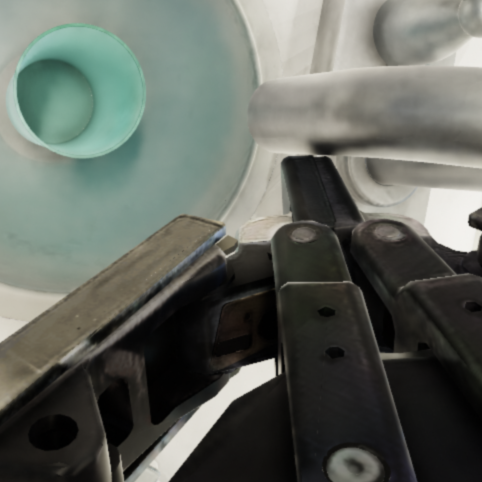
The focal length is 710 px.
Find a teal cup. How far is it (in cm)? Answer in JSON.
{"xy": [86, 76], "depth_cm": 31.0}
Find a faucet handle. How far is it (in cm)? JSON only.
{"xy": [439, 20], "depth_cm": 25.0}
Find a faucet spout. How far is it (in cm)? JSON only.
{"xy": [401, 140], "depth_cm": 13.8}
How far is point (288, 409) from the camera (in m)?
0.090
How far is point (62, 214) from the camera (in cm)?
30.4
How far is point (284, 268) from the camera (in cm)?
11.5
